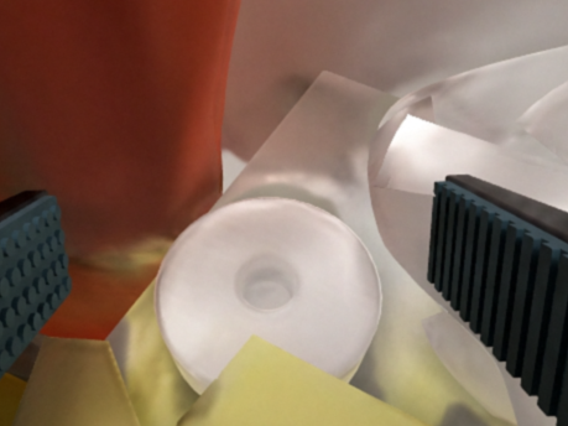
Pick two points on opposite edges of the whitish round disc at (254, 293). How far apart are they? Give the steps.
True span ≈ 5.9 cm
Endpoints: (154, 302), (379, 283)
Apparent span = √((379 − 154)² + (302 − 283)²) = 226 px
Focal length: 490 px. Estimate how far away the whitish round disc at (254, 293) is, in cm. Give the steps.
Depth = focal length × true span ÷ apparent span = 490 × 5.9 ÷ 226 = 12.8 cm
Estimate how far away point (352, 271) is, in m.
0.131
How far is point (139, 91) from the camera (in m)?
0.120
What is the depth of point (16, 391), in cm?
21.4
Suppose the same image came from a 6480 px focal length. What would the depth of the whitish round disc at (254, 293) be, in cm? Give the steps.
Depth = focal length × true span ÷ apparent span = 6480 × 5.9 ÷ 226 = 169.2 cm
